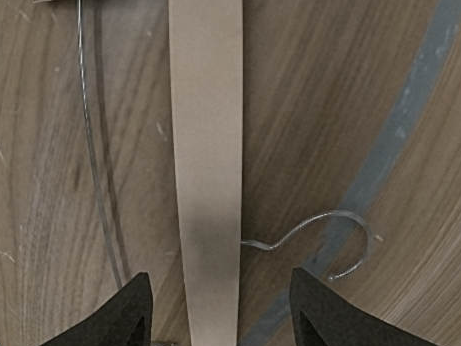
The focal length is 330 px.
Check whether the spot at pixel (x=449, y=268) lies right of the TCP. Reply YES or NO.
YES.
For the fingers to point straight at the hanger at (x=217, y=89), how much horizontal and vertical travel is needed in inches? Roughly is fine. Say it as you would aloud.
Zero inches to the left, then two inches up.
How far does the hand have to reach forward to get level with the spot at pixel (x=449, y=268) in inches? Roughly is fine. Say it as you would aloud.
Two inches.
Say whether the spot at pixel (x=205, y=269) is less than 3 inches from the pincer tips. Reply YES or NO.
YES.
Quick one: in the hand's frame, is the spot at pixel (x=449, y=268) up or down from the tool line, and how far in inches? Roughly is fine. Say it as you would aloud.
Three inches down.
